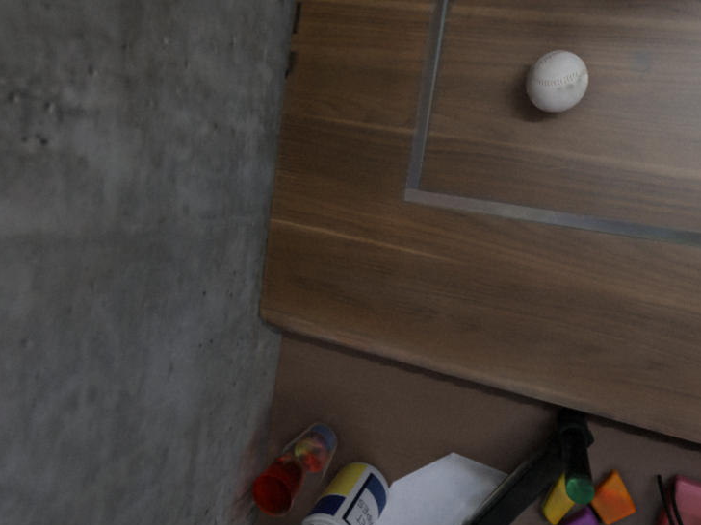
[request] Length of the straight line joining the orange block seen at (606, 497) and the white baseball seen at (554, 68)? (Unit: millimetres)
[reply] 664
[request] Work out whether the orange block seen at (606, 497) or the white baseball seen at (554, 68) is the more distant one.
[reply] orange block
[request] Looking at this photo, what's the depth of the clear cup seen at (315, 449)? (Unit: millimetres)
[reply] 903
